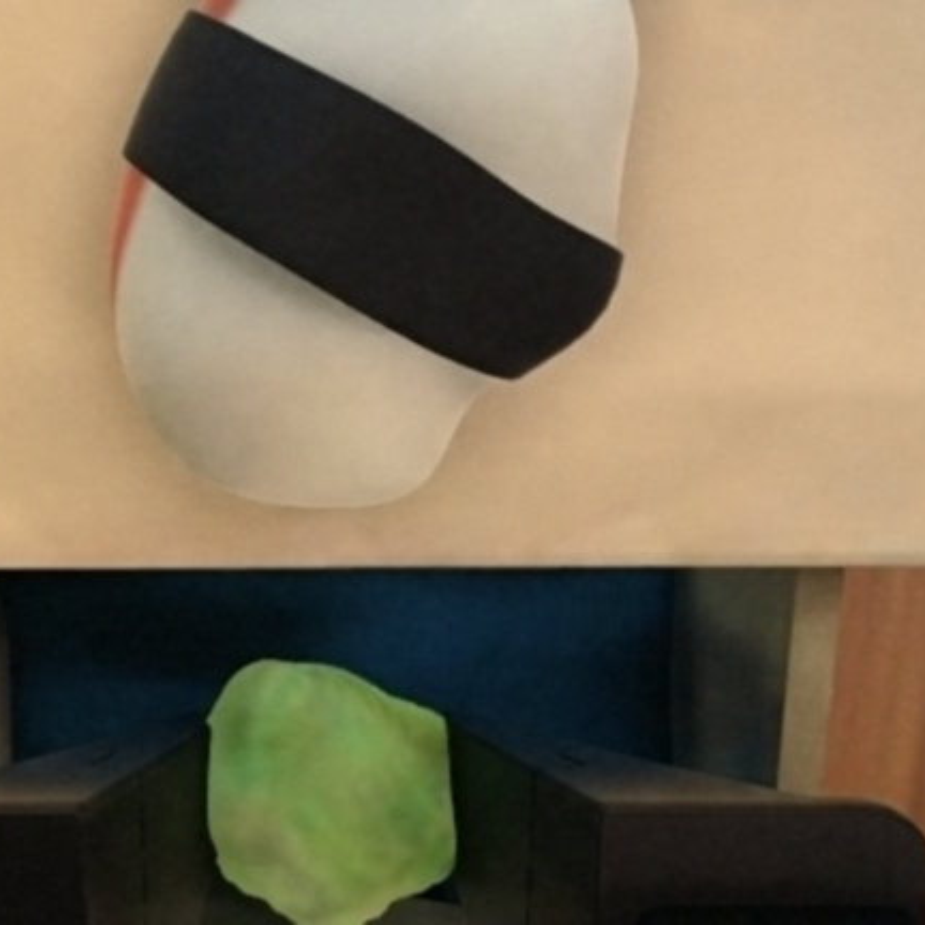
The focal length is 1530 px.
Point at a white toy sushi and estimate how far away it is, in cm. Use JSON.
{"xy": [369, 193], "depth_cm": 10.7}
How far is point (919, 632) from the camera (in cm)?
27.0
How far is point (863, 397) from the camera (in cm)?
15.3
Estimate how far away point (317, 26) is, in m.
0.111
